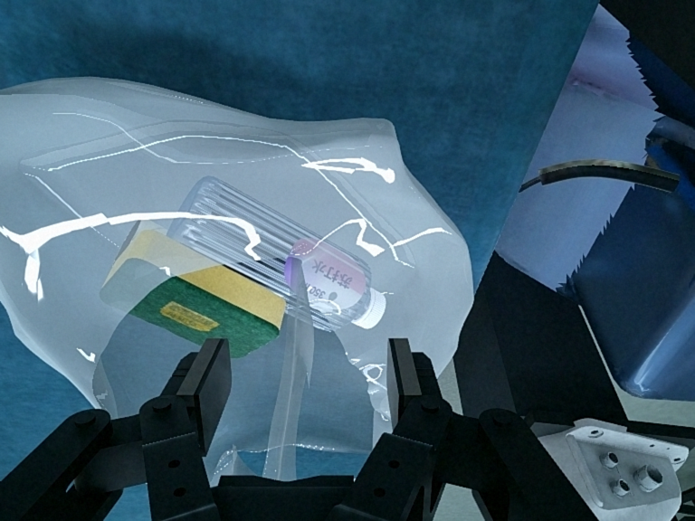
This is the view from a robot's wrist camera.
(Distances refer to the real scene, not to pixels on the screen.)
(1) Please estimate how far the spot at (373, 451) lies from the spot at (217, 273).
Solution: 0.243m
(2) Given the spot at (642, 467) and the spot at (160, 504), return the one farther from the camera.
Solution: the spot at (642, 467)
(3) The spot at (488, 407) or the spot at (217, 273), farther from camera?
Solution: the spot at (488, 407)
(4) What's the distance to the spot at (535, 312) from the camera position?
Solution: 0.721m
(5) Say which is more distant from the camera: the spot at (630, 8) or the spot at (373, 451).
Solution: the spot at (630, 8)
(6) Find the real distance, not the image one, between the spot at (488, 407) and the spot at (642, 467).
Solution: 0.175m
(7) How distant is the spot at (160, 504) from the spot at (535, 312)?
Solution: 0.681m
